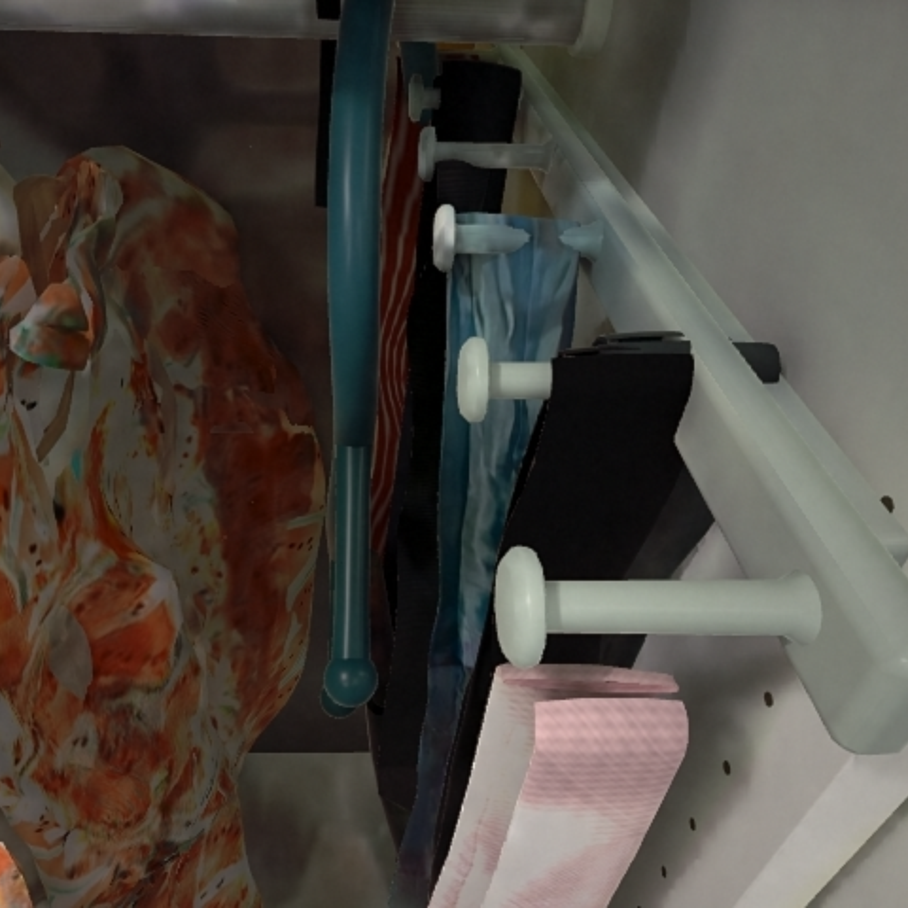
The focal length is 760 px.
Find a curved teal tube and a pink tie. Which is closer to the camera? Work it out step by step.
Curved teal tube: pixel (360, 322), depth ~ 27.5 cm
Pink tie: pixel (583, 751), depth ~ 13.8 cm
Comparison: 13.8 < 27.5
Closer: pink tie
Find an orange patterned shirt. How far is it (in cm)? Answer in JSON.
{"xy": [8, 727], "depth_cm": 37.1}
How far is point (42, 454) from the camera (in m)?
0.395
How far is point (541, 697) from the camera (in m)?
0.157
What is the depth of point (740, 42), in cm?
20.1
